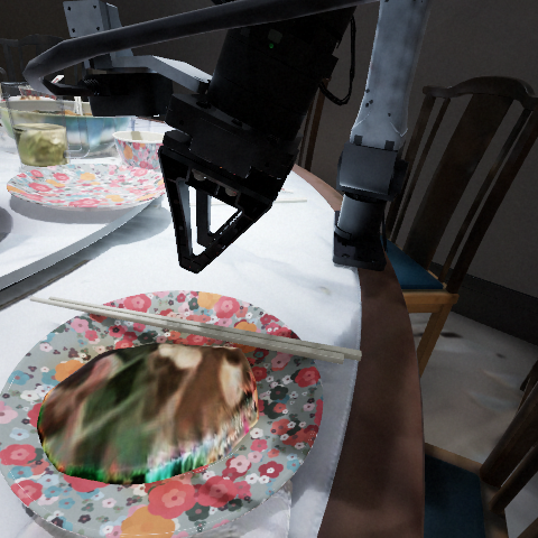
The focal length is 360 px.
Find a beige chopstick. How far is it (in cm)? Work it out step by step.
Location: (221, 334)
Opposite edges: (31, 297), (343, 359)
Span in the image = √((343 − 31)² + (359 − 297)²) = 318 px
Actual span ≈ 26.6 cm
Depth = focal length × actual span ÷ span in the image = 360 × 26.6 ÷ 318 = 30.1 cm
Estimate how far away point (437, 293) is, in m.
1.062
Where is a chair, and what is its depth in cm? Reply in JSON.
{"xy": [461, 483], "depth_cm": 52.8}
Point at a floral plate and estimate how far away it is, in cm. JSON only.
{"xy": [61, 192], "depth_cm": 51.3}
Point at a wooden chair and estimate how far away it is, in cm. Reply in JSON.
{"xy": [461, 170], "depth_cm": 106.6}
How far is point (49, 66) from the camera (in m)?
0.107
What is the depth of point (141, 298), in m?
0.332
